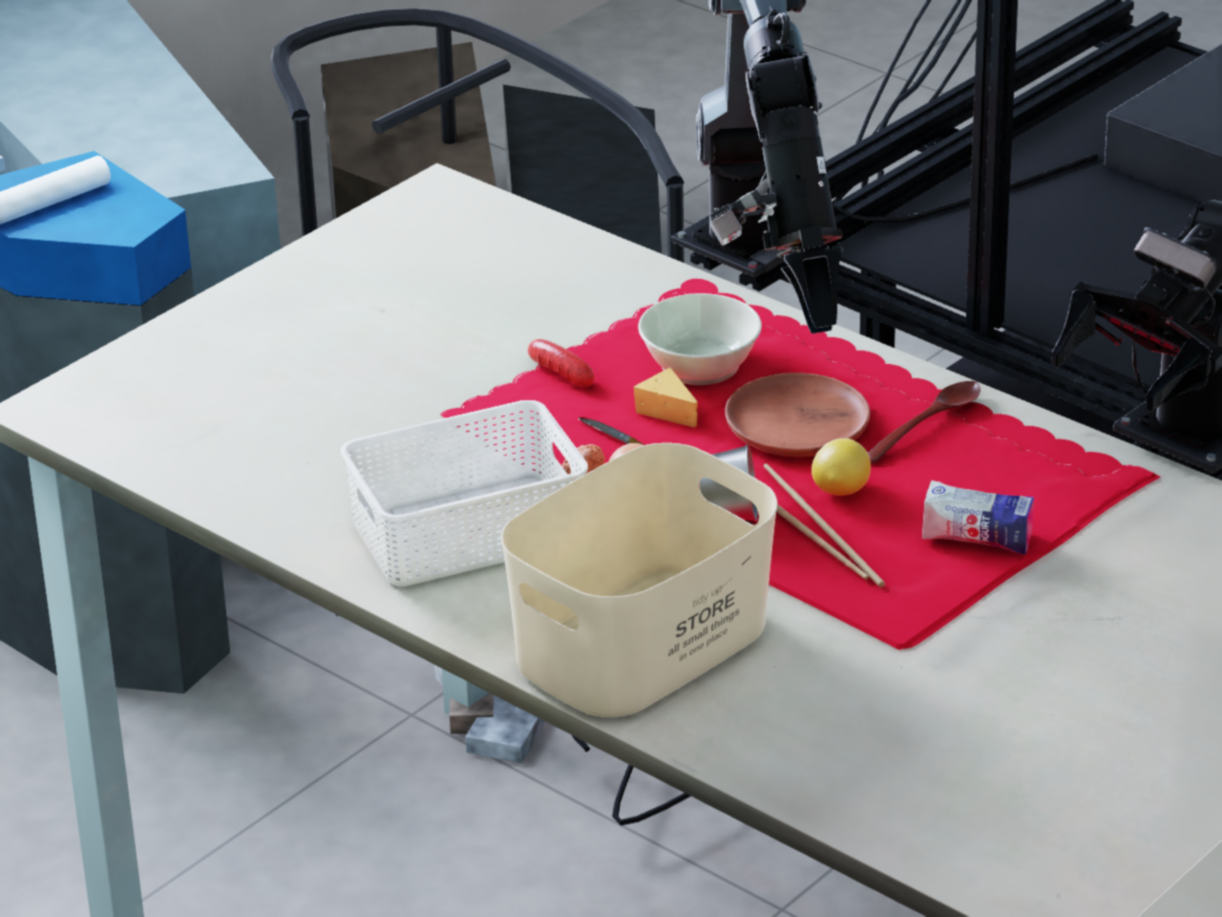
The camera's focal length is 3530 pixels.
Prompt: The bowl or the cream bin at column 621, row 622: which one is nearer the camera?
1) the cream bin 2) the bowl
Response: 1

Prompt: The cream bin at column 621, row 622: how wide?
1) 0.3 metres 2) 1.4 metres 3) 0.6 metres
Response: 1

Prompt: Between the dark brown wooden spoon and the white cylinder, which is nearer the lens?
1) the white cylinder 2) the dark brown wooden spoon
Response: 2

